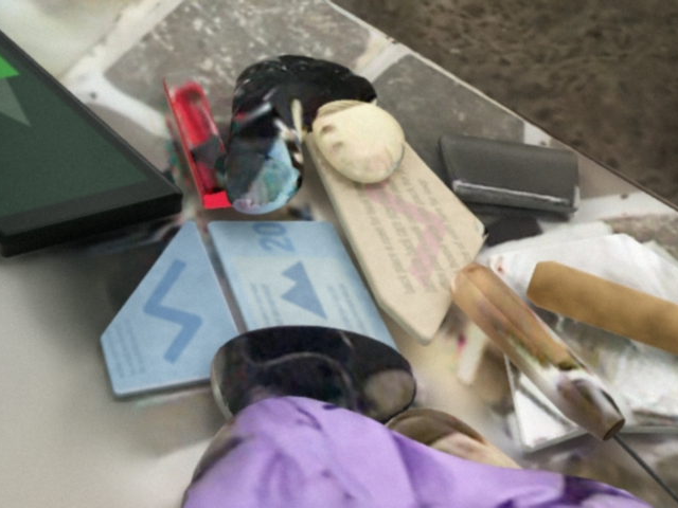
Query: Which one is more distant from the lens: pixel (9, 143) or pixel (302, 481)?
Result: pixel (9, 143)
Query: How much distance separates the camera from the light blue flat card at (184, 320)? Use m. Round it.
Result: 0.78 meters
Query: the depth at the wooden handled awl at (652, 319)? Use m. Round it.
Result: 0.77 meters
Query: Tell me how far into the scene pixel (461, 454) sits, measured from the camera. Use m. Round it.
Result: 0.73 meters
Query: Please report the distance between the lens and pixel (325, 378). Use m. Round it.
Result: 0.74 meters
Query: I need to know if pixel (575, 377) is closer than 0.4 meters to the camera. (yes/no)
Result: no
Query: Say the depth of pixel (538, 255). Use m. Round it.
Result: 0.80 meters
